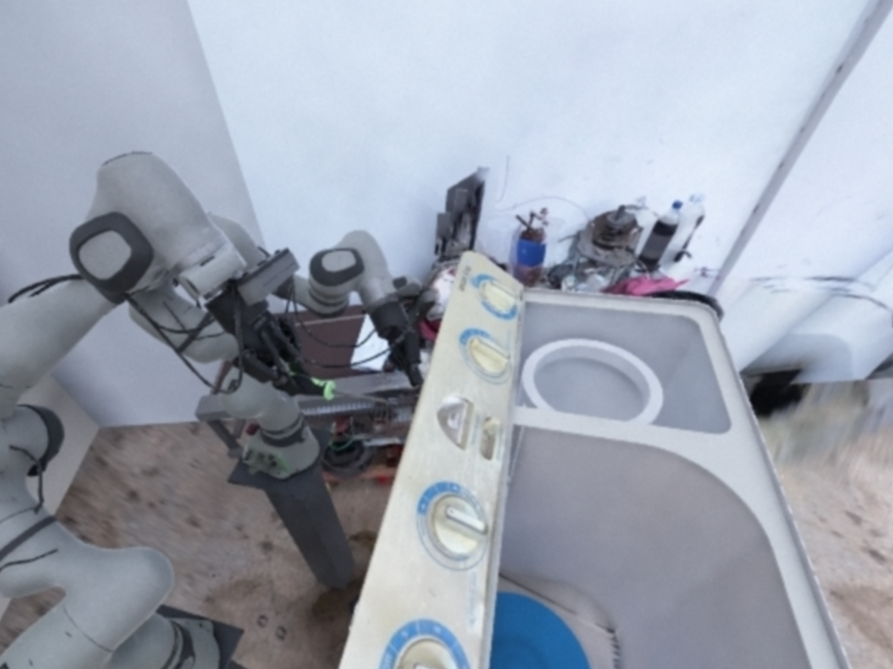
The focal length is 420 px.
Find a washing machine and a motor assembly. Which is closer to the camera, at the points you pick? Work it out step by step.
Washing machine: at (515, 625), depth ≈ 81.9 cm
Motor assembly: at (599, 239), depth ≈ 157.8 cm
Compare the depths: 81.9 < 157.8
Closer to the camera: washing machine
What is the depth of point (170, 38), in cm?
126.8
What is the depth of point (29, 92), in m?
1.355
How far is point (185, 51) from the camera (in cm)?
129.2
